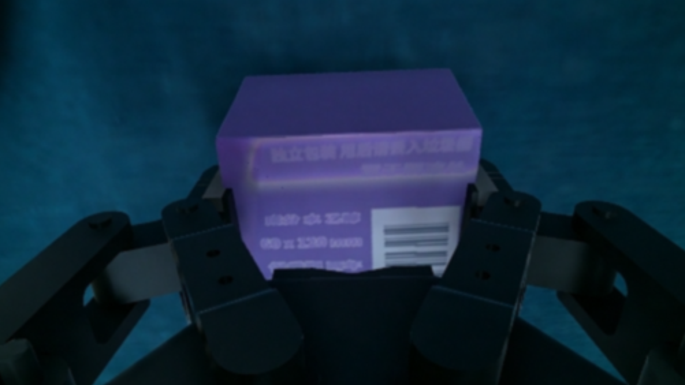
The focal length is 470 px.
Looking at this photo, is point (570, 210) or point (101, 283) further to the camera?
point (570, 210)

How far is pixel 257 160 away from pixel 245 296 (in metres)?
0.052

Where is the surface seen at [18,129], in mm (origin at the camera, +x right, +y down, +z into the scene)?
(-115, -23, 166)

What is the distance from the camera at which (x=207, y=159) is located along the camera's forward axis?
174 mm

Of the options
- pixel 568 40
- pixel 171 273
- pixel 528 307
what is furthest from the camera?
pixel 528 307

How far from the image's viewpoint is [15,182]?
0.587ft

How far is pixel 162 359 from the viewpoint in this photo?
0.232 ft

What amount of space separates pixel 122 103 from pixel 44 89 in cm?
2.5

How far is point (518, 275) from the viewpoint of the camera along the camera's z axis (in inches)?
3.05

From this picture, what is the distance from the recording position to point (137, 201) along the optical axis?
0.185 metres

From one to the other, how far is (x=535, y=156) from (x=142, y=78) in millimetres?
142

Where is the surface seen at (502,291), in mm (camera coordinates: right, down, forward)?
(25, 16, 74)

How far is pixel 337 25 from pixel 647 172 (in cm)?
13.0

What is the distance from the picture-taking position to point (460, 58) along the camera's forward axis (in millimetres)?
153

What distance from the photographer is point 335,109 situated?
0.415 feet

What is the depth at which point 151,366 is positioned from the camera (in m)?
0.070

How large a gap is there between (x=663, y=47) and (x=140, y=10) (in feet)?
0.546

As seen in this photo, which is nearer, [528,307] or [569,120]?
[569,120]

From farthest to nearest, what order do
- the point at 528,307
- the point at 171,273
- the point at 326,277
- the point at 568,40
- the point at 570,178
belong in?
the point at 528,307, the point at 570,178, the point at 568,40, the point at 171,273, the point at 326,277

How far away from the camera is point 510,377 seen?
0.217 feet

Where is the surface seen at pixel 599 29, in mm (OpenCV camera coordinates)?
(81, -52, 148)

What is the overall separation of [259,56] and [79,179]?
0.087 metres

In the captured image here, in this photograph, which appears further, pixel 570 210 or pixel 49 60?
pixel 570 210
